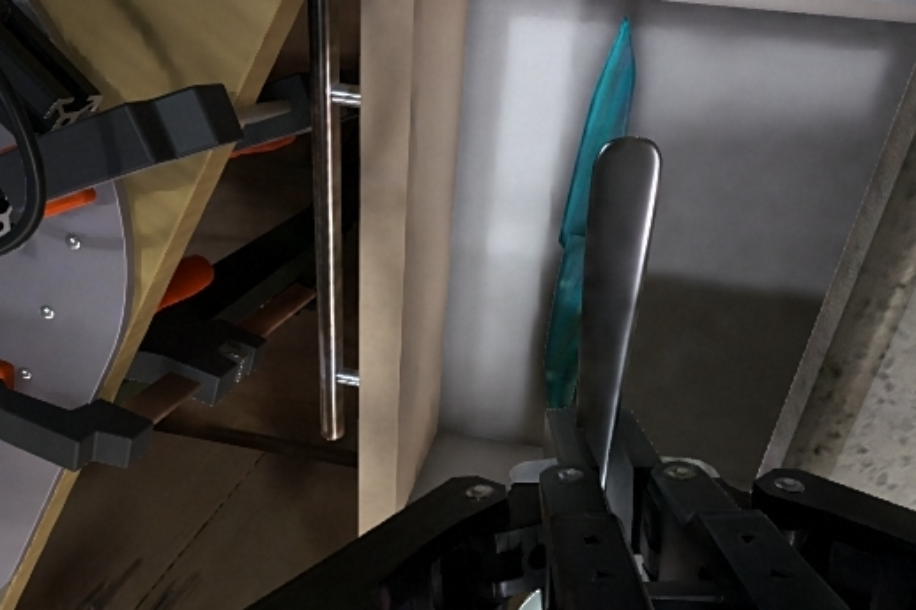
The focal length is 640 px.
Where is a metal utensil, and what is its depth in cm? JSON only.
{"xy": [610, 230], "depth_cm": 12.7}
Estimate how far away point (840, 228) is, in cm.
29.3
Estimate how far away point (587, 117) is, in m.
0.28
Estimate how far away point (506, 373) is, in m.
0.36
